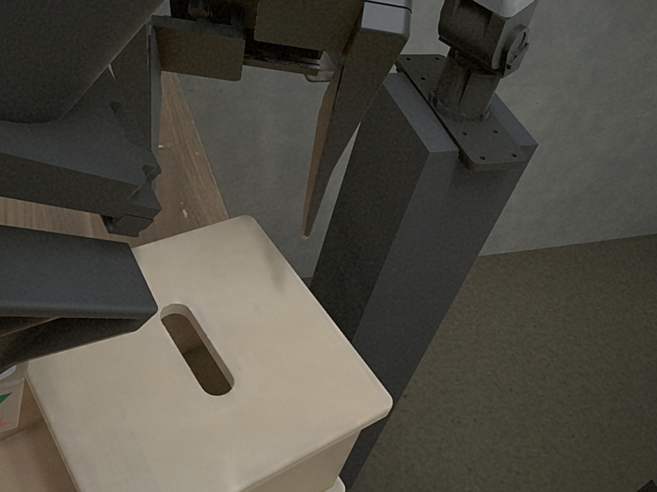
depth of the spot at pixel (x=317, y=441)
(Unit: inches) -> 12.9 inches
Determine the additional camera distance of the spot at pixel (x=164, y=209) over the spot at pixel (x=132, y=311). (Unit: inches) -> 16.1 inches
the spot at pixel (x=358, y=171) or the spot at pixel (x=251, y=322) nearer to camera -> the spot at pixel (x=251, y=322)
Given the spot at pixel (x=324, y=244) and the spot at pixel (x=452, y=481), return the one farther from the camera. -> the spot at pixel (x=452, y=481)
